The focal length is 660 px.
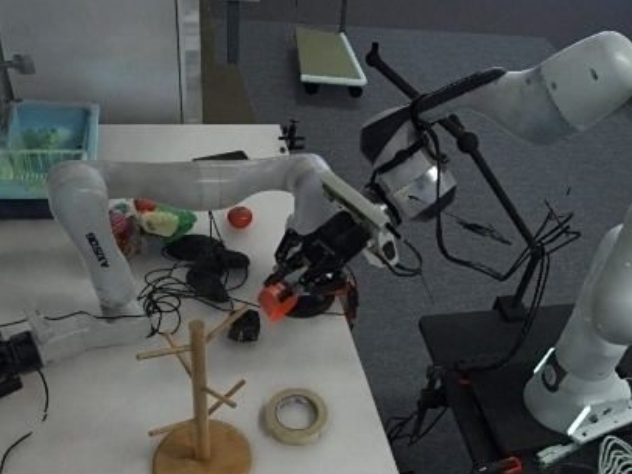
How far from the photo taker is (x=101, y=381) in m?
1.29

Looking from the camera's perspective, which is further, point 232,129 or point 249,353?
point 232,129

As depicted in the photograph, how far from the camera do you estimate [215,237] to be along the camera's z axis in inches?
64.87

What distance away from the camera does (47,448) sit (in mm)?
1173

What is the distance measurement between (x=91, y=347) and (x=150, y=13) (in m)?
0.97

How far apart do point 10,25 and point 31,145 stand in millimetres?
295

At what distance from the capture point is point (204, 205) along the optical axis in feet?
4.00

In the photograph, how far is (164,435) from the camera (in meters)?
1.21

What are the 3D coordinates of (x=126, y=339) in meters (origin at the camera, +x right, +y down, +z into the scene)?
(-0.363, 0.203, 1.337)

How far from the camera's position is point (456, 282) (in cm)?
270.9

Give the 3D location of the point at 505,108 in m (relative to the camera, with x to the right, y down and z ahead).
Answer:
(0.261, -0.178, 0.889)

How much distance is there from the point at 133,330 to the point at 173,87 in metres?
0.93

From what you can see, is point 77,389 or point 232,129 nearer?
point 77,389

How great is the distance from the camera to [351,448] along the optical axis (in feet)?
3.96

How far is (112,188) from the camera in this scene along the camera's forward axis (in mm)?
1201

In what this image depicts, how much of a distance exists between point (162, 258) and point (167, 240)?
4.5 centimetres

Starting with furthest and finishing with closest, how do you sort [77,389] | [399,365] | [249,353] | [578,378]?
[399,365]
[249,353]
[77,389]
[578,378]
